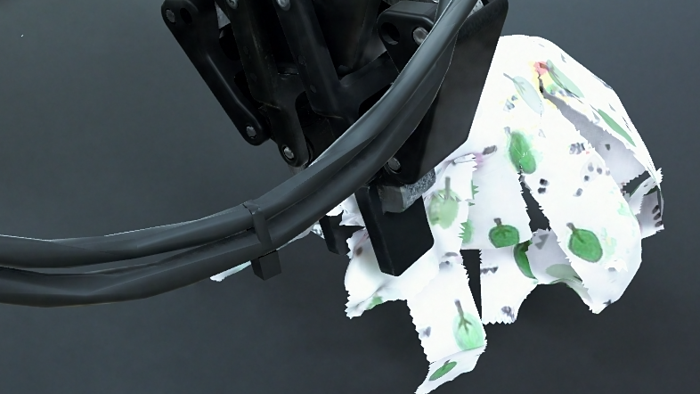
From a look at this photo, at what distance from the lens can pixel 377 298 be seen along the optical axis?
0.317 meters

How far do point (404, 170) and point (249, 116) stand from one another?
72 mm

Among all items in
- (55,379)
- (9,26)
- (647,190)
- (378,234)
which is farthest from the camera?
(9,26)

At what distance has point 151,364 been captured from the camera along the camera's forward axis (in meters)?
0.408

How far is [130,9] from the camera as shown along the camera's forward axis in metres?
0.643

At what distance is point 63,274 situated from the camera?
0.129 m

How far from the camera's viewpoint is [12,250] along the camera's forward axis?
0.121m

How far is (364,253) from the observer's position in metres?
0.306

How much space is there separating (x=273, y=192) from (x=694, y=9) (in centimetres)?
57.5

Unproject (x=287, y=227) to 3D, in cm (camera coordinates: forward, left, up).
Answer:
(14.8, 1.1, -0.5)

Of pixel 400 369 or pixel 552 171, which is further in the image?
pixel 400 369

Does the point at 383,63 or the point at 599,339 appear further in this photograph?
the point at 599,339

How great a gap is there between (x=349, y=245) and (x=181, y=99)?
0.297 m

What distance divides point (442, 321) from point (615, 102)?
0.115 m

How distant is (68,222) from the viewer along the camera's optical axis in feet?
1.569

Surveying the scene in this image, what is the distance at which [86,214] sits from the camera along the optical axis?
483mm

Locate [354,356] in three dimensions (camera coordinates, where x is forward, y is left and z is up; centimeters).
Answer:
(41.0, -0.2, -7.8)
